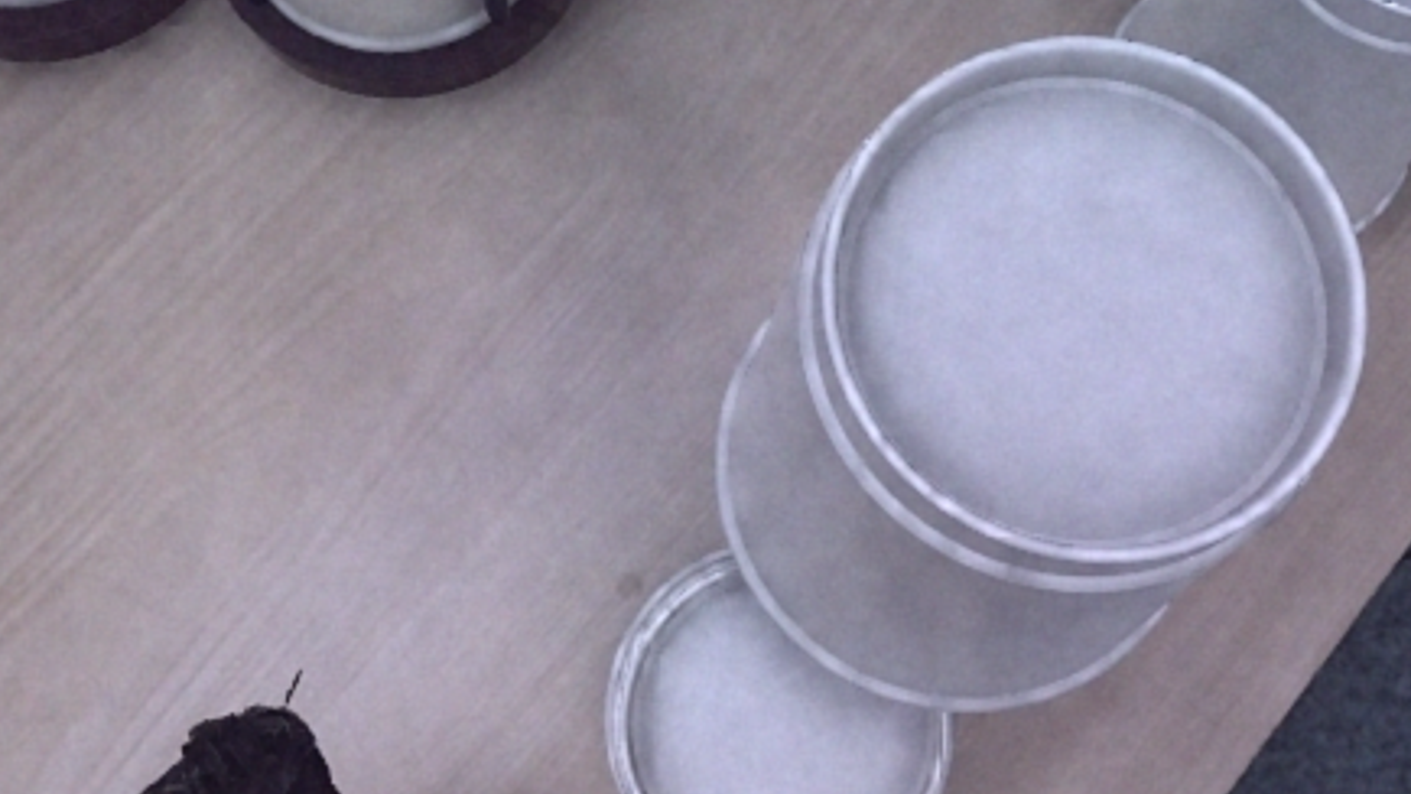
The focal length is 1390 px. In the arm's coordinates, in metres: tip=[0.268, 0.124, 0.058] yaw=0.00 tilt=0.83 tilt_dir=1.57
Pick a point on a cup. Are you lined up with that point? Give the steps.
Cup: pixel (967, 301)
Spot straight below the gripper: (814, 717)
Offset right in the picture ≈ 0.015 m
Offset up in the picture ≈ 0.048 m
Picture right, in the arm's axes = (cos(yaw), sin(yaw)) = (cos(0.00), sin(0.00)) = (1.000, 0.000)
Picture up, in the arm's axes = (-sin(yaw), cos(yaw)) = (0.000, 1.000)
Move = offset right · picture right + offset up · picture up = 0.015 · (1.000, 0.000) + 0.048 · (0.000, 1.000) = (0.015, 0.048) m
Goal = tip + move = (0.268, 0.124) + (0.015, 0.048) = (0.283, 0.172) m
Length of the move = √(0.015² + 0.048²) = 0.050 m
Lined up (within 0.02 m)? 0.050 ≥ 0.02, so no
